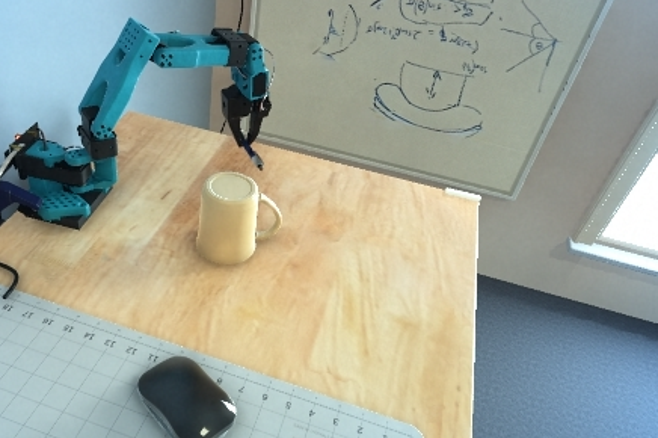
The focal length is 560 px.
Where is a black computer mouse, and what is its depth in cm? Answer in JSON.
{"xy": [198, 419], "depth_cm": 51.4}
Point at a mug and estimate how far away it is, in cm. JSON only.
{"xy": [221, 215], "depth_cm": 67.2}
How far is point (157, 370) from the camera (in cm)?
56.0
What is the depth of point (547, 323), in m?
1.75
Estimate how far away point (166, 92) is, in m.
1.39
